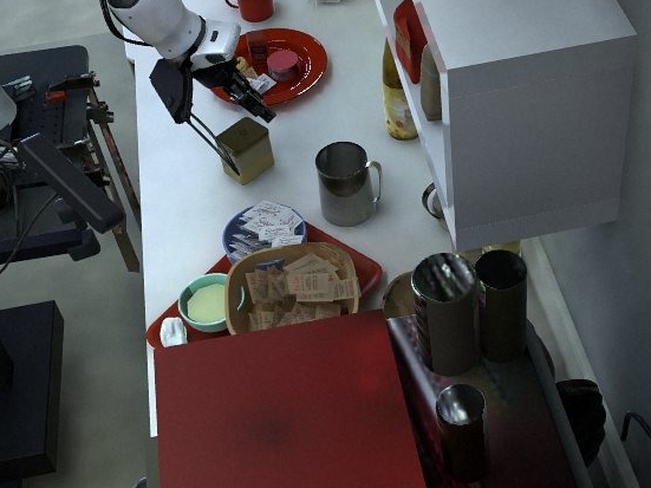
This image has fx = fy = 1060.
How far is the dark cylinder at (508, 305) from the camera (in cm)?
108.2
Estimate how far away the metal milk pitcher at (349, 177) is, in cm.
193.1
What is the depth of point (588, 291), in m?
1.492
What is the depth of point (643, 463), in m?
1.386
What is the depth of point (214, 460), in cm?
98.8
